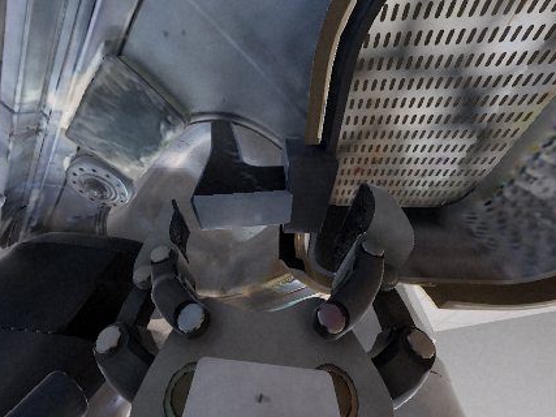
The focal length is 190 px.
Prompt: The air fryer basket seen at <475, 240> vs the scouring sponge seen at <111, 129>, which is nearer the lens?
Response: The scouring sponge.

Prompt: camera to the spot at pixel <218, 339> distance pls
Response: About 59 mm.

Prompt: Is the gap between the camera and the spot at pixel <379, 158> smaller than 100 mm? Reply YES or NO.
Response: NO.

